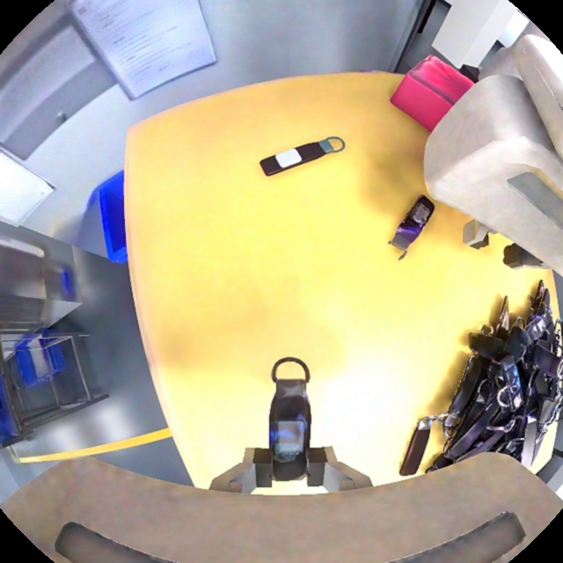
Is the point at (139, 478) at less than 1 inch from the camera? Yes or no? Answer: no
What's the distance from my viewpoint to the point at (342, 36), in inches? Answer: 17.2 inches
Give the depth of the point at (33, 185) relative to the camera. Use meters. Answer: 0.436 meters
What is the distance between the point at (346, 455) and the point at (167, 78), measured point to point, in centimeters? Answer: 76.5 centimeters
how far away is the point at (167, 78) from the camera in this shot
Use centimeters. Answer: 41.4 centimeters
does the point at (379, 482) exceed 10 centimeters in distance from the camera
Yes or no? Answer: yes
